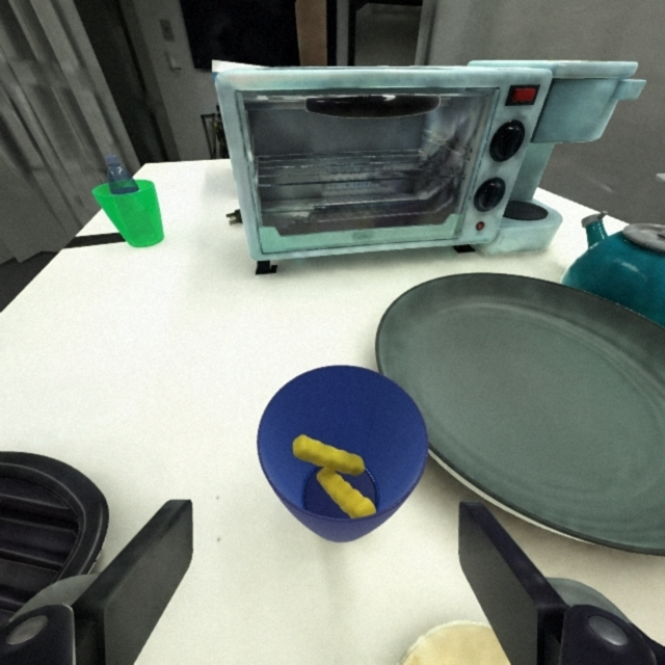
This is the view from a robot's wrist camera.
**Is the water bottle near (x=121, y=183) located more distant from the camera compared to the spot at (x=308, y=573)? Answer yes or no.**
Yes.

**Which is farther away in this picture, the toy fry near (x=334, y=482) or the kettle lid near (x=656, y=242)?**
The kettle lid.

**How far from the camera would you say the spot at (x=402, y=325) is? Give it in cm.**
About 30 cm.

